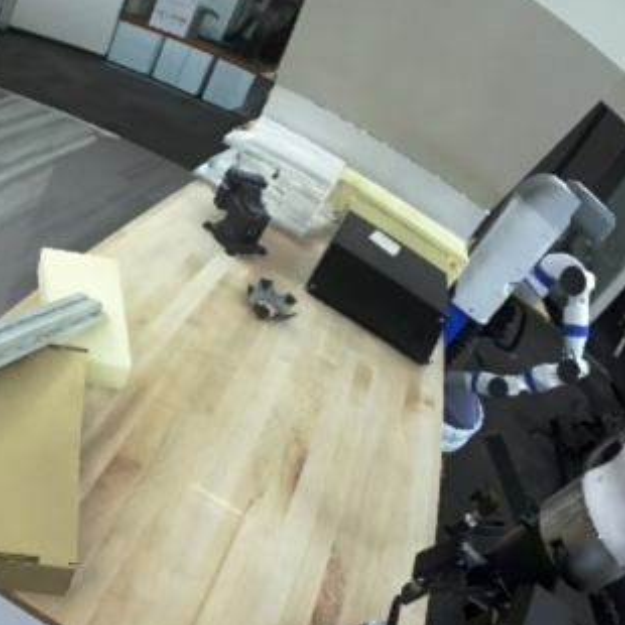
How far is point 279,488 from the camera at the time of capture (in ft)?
2.394

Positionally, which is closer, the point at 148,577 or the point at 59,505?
the point at 59,505

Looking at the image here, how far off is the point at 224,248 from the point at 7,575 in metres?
0.874

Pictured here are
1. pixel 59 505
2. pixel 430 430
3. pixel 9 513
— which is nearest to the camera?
pixel 9 513

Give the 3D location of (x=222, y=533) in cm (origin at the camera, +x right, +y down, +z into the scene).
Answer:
(-11.3, 28.9, 62.3)

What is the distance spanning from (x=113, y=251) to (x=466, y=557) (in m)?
0.844

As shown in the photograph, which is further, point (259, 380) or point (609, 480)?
point (259, 380)

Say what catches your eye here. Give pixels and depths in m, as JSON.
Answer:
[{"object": "black equipment case", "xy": [414, 301], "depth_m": 1.148}, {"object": "brown cardboard box", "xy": [5, 466], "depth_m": 0.445}, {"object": "dark grey vise", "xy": [232, 228], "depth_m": 1.187}, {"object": "silver metal bar", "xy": [35, 323], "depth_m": 0.560}]

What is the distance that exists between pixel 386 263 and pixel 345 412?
15.58 inches

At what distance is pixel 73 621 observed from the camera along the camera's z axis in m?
0.433

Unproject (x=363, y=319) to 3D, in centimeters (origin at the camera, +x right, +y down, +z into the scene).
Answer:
(11.9, 1.5, 119.4)

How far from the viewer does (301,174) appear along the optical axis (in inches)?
56.76

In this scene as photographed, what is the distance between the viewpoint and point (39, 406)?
1.714ft

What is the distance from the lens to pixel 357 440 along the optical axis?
90.6 centimetres

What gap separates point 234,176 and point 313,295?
327mm

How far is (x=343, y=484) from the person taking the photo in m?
0.805

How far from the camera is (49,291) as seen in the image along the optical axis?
2.360ft

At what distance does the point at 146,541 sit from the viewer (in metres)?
0.556
